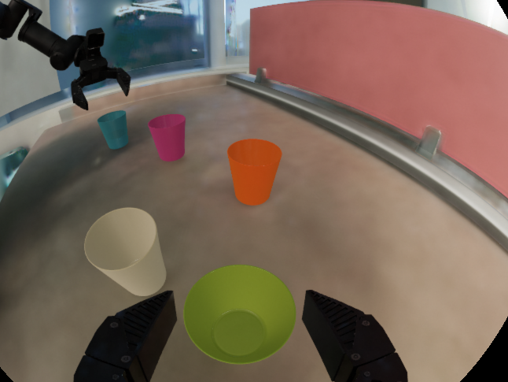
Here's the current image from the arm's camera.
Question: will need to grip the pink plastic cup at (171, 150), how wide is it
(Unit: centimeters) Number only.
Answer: 6.7

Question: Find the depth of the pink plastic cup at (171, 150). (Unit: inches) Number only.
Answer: 16.6

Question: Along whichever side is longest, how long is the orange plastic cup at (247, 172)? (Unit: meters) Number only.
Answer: 0.104

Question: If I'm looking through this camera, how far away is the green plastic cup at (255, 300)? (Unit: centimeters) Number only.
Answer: 17.9

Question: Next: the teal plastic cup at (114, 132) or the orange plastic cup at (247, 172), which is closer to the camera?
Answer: orange plastic cup

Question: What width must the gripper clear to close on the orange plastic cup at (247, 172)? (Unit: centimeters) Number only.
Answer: 6.8

